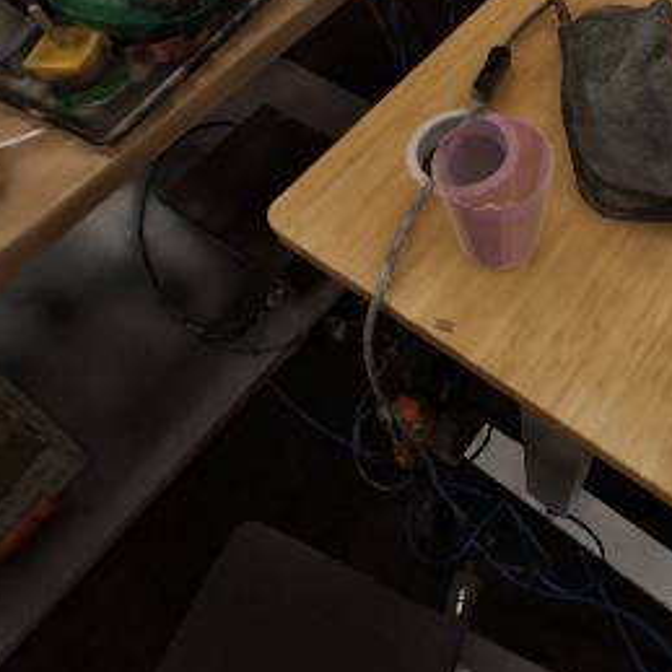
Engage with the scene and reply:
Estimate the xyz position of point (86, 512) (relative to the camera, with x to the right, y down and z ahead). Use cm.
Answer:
(-41.7, 31.0, 128.1)

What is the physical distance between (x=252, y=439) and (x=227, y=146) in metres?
0.756

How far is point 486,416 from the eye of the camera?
1.137m

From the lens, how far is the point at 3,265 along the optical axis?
67.7 cm

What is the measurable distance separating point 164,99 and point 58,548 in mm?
904

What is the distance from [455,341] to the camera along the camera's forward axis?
0.381 metres

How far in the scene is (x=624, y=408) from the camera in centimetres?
32.7

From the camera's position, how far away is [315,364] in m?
1.308

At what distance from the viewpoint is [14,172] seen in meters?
0.711

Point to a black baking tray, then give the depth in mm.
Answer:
(27,99), 760 mm

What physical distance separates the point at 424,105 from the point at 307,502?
88.4 cm

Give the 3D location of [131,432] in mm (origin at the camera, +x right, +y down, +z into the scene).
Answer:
(-362, 172, 1324)

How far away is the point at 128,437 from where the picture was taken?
1.321m

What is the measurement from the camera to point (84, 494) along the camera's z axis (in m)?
1.299
